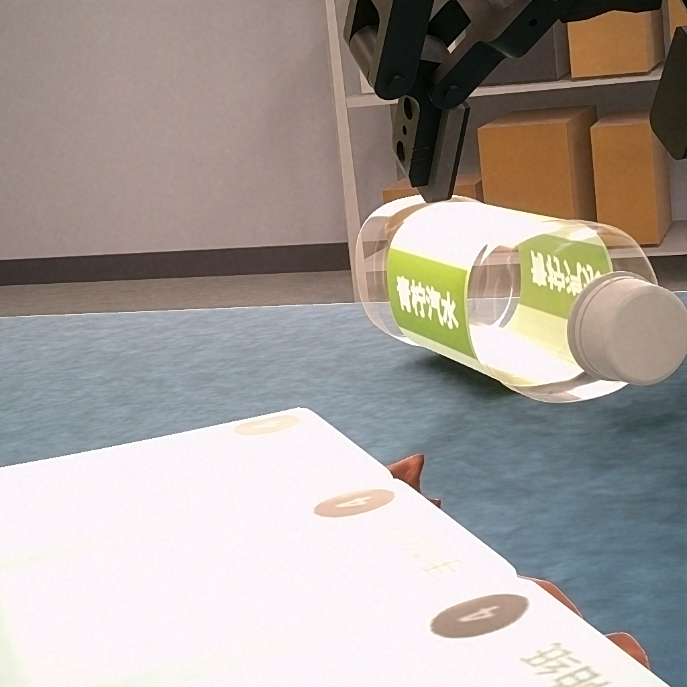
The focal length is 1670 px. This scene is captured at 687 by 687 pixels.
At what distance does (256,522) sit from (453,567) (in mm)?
42

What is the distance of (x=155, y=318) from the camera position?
735mm

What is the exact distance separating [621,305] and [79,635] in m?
0.274

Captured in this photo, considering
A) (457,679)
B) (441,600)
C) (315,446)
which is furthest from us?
(315,446)

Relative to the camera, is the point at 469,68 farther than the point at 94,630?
Yes

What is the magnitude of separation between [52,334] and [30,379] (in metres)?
0.082

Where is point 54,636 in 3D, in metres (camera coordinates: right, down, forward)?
(-0.041, 0.041, 0.235)

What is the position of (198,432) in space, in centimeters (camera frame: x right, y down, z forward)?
(-2.8, 1.7, 32.9)

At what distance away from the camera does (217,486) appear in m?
0.294

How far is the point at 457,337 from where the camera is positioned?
1.801 feet

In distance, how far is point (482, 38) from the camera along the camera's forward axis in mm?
452

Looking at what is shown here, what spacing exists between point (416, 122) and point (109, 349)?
0.248m

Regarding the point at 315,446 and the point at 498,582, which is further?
the point at 315,446

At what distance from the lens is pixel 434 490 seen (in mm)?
460

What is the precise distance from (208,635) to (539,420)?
295mm

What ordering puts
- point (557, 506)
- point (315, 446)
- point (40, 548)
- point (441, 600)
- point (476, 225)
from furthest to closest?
point (476, 225) > point (557, 506) > point (315, 446) > point (40, 548) > point (441, 600)

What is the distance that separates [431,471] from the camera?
0.476 meters

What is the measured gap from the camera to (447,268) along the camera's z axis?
55.0 cm

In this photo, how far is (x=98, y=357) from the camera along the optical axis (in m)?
0.670

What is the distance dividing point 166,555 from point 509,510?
0.189 meters

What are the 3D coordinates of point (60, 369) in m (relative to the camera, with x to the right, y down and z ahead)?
(-0.111, 0.010, 0.658)

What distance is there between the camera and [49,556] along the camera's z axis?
269 millimetres

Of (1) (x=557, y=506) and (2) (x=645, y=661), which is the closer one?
(2) (x=645, y=661)
